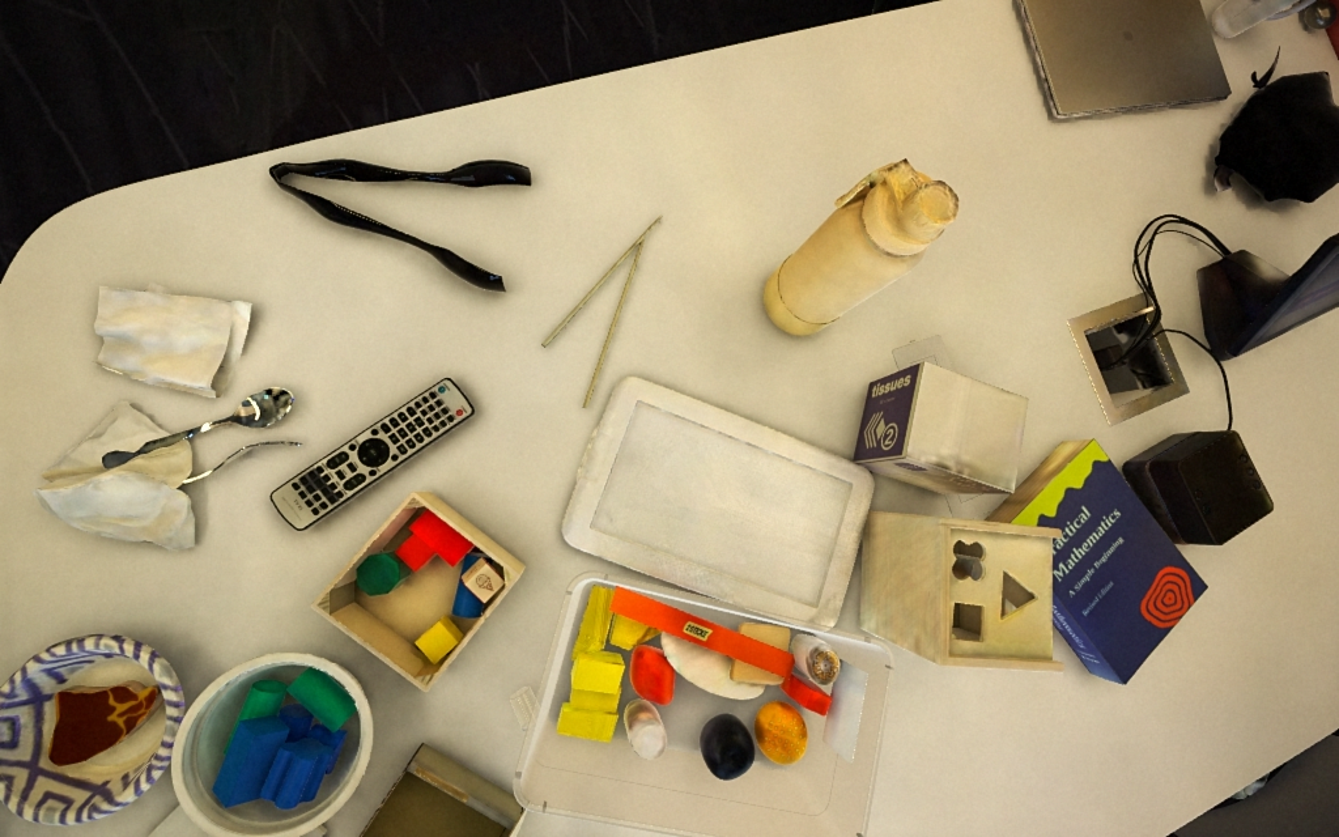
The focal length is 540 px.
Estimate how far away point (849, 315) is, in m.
0.697
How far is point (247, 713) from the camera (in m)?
0.486
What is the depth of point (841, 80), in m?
0.743
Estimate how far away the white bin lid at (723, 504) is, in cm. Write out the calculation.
Actual size ≈ 34.3 cm
Opposite edges: (584, 454), (856, 553)
Size in pixels = √((856 - 584)² + (553 - 454)²) = 289 px
Distance = focal length × actual size / size in pixels = 540 × 34.3 / 289 = 64.1 cm
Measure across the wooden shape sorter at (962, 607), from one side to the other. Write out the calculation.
Actual size ≈ 14.0 cm
Opposite edges: (959, 668), (968, 519)
Size in pixels = √((968 - 959)² + (668 - 519)²) = 149 px
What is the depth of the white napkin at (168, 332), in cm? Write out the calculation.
Actual size ≈ 9.9 cm
Opposite edges: (157, 385), (177, 291)
Size in pixels = √((177 - 157)² + (385 - 291)²) = 96 px
Distance = focal length × actual size / size in pixels = 540 × 9.9 / 96 = 55.7 cm
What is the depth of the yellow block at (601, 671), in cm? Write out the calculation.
Actual size ≈ 5.1 cm
Opposite edges: (572, 667), (622, 674)
Size in pixels = √((622 - 572)² + (674 - 667)²) = 50 px
Distance = focal length × actual size / size in pixels = 540 × 5.1 / 50 = 55.1 cm
